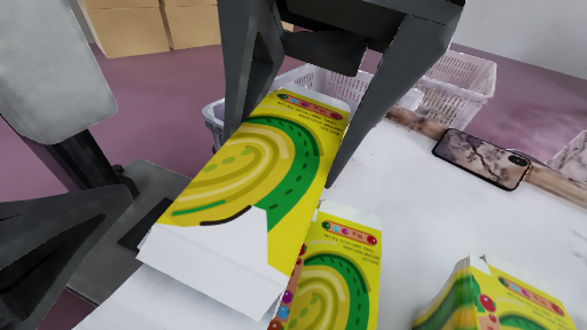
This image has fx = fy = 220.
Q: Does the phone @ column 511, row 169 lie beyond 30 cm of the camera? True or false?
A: true
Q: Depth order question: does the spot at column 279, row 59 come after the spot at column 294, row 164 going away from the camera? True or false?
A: true
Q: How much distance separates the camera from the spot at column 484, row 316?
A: 15.0 cm
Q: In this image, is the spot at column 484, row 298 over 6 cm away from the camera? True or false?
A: true
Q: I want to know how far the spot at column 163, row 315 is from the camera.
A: 7.5 cm
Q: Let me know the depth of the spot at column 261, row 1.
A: 10.2 cm
